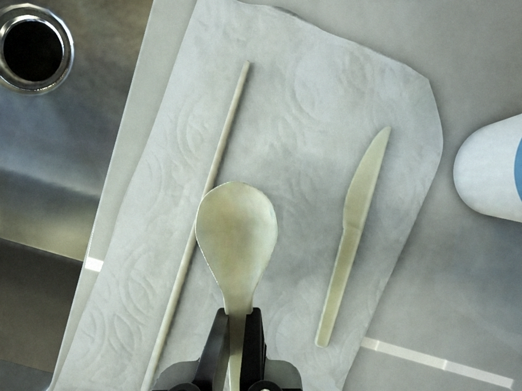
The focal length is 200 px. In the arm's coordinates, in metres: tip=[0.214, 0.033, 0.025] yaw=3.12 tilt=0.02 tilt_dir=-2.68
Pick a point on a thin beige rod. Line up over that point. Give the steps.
Thin beige rod: at (177, 292)
Spot straight below the gripper: (244, 290)
Gap right in the image: about -0.042 m
Gap up in the image: about 0.002 m
Image right, in the arm's axes = (cos(yaw), sin(yaw)) = (cos(3.12), sin(3.12)) = (-1.000, 0.022)
Image up, in the arm's axes = (-sin(yaw), cos(yaw)) = (-0.022, -1.000)
Move = gap right * image right + gap up * image up = -0.042 * (-1.000, 0.022) + 0.002 * (-0.022, -1.000) = (0.042, -0.003) m
Target = tip + move = (0.214, 0.033) + (0.042, -0.003) = (0.256, 0.030) m
Distance to move = sqrt(0.042^2 + (-0.003)^2) = 0.042 m
Lined up before moving (within 0.02 m)? 0.042 >= 0.02, so no
